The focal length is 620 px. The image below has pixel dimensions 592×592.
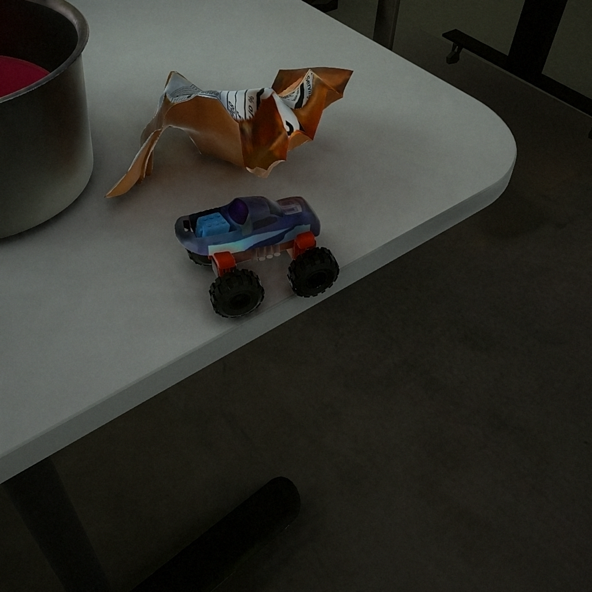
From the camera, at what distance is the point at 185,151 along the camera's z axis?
1.326 ft

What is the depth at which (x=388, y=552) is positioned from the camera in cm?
97.5

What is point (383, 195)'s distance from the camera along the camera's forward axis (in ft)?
1.263

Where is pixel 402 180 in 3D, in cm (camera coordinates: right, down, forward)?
(6.9, -7.5, 39.7)

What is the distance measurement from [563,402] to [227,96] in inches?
41.87

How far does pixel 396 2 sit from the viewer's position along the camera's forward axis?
899 millimetres

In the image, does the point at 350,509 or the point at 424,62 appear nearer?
the point at 350,509

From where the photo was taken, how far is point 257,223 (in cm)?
29.0

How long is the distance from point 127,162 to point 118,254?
0.084 metres

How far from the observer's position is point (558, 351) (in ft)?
4.184

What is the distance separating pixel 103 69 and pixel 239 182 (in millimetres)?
172

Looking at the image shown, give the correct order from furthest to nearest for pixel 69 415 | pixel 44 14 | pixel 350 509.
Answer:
pixel 350 509 → pixel 44 14 → pixel 69 415

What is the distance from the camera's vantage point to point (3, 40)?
39.0 cm

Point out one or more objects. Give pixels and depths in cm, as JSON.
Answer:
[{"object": "toy truck", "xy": [206, 243], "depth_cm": 28.5}, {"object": "snack bag", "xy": [252, 137], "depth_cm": 33.2}]

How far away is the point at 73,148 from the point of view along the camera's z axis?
0.342 m

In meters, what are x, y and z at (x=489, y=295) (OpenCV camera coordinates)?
(0.432, -0.002, 1.373)

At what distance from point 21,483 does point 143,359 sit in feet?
0.875

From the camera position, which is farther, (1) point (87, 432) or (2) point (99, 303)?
(2) point (99, 303)
